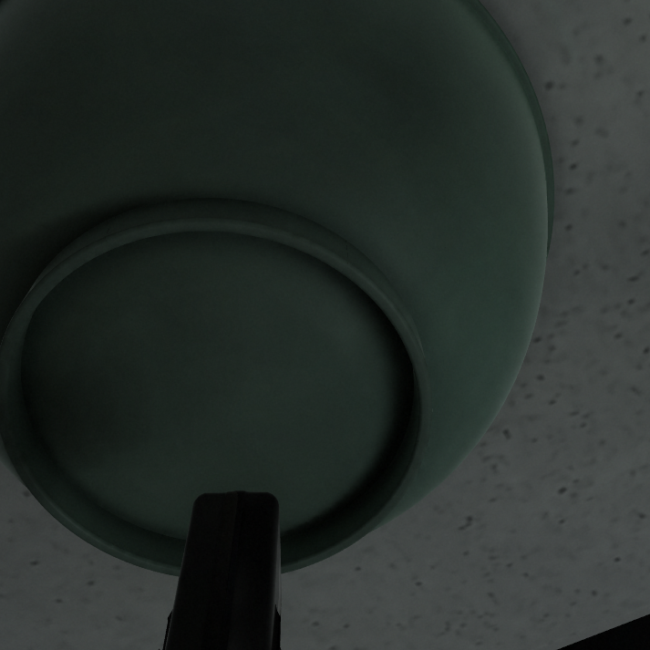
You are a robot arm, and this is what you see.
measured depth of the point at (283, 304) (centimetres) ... 14.3
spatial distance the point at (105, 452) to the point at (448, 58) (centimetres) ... 10.2
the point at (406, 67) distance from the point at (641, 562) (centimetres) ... 20.9
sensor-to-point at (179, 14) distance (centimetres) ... 14.8
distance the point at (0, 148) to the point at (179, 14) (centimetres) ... 4.0
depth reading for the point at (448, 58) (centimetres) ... 16.5
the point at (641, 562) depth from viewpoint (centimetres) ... 28.8
